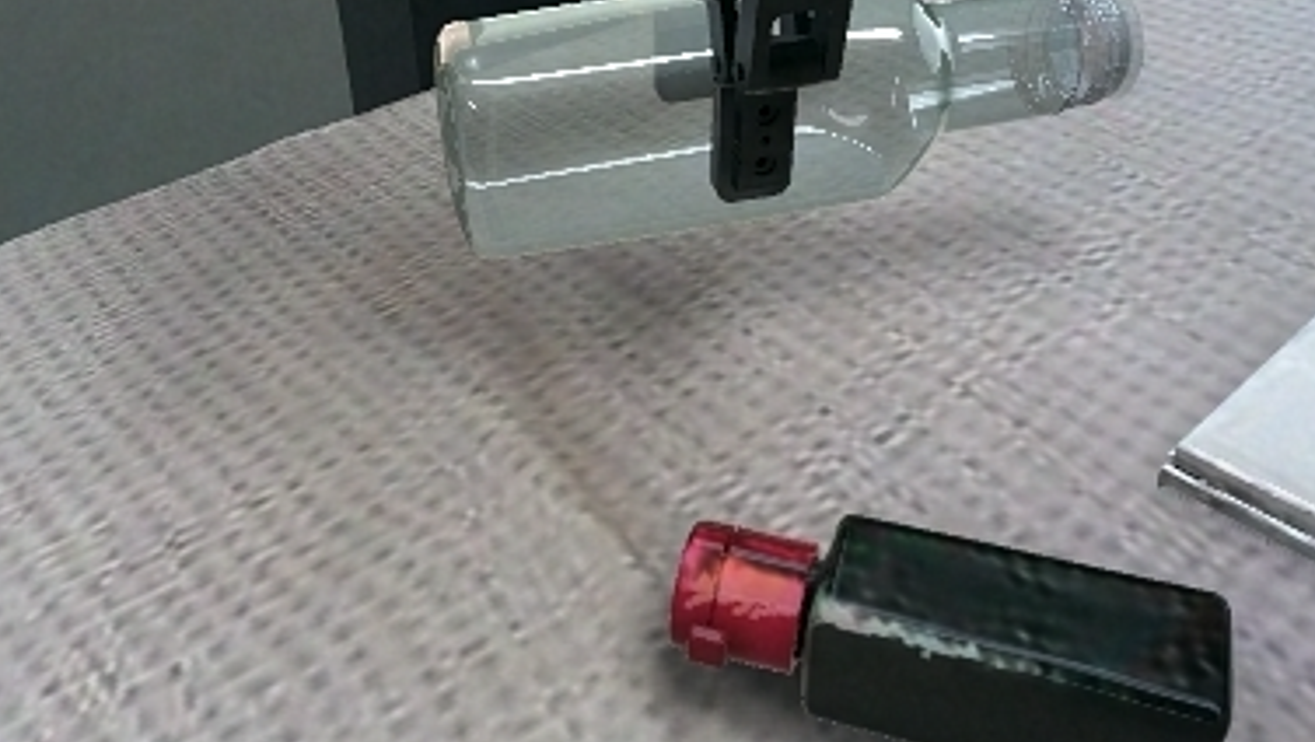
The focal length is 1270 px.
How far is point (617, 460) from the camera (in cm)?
34.9
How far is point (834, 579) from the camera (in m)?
0.26
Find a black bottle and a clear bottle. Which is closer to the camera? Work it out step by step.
Black bottle: pixel (981, 610), depth ≈ 25.5 cm
Clear bottle: pixel (519, 96), depth ≈ 34.8 cm
Comparison: 25.5 < 34.8
Closer to the camera: black bottle
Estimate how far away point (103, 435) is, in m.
0.38
